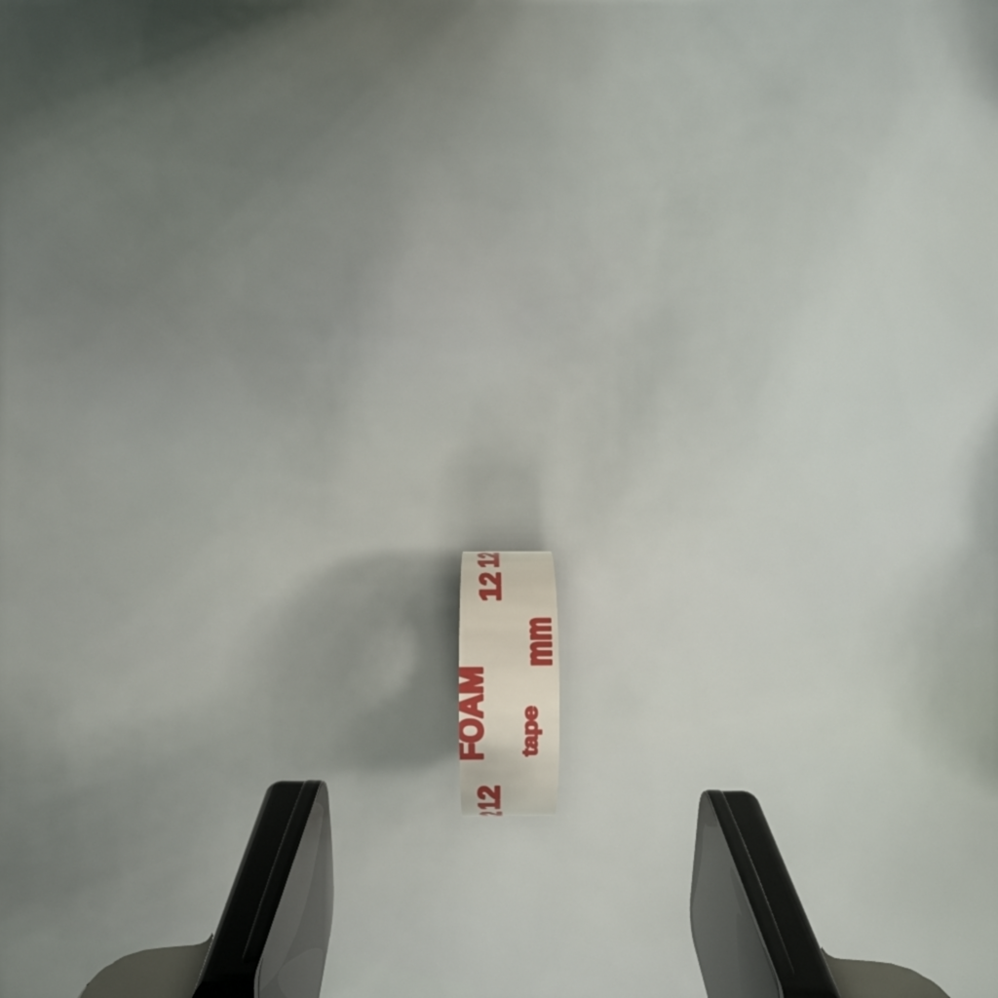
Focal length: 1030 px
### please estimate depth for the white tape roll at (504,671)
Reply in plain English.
From the lens, the white tape roll at (504,671) is about 16.1cm away.

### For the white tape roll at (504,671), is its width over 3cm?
no

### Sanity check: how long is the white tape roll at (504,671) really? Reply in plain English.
Measured end to end, the white tape roll at (504,671) is approximately 4.3cm.

